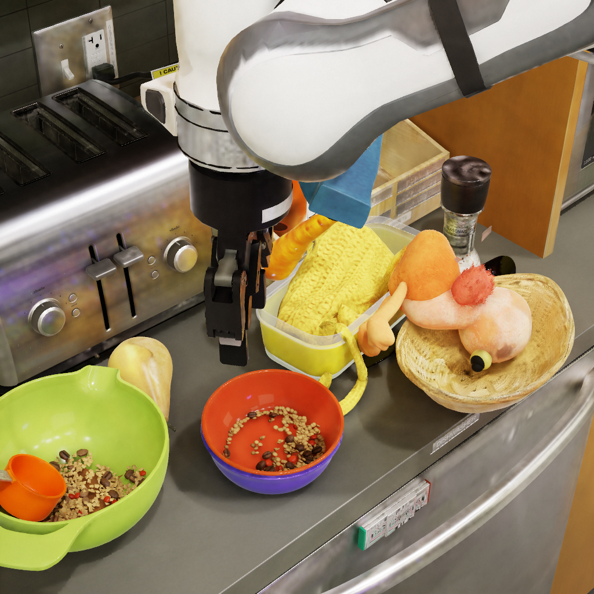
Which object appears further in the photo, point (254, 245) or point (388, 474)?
point (388, 474)

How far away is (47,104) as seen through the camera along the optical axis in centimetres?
130.0

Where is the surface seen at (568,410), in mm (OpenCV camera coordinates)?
(317, 133, 1333)

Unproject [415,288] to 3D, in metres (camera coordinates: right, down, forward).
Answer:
(0.126, -0.009, 1.210)

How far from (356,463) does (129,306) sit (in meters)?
0.30

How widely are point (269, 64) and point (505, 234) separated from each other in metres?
0.88

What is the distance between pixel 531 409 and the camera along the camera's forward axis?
131.7cm

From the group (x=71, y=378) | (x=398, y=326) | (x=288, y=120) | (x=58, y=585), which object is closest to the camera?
(x=288, y=120)

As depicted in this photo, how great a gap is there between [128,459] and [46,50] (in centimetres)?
52.2

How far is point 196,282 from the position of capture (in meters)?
1.29

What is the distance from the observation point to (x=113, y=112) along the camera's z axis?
1285 mm

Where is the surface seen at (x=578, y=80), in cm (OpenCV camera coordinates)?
(31.6, -24.2, 127.8)

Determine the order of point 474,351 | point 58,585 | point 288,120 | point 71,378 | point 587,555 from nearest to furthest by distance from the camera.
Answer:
point 288,120 < point 58,585 < point 71,378 < point 474,351 < point 587,555

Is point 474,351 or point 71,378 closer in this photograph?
point 71,378

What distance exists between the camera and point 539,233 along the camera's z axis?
1.42 meters

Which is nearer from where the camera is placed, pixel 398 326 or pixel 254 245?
pixel 254 245

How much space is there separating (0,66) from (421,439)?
649mm

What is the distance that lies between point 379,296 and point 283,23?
0.68 meters

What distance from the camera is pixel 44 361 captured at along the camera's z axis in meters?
1.19

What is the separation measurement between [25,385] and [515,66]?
2.207 feet

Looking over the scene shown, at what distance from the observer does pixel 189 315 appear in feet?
4.37

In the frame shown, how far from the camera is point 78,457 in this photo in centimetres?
113.8

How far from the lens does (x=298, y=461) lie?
1.13 m
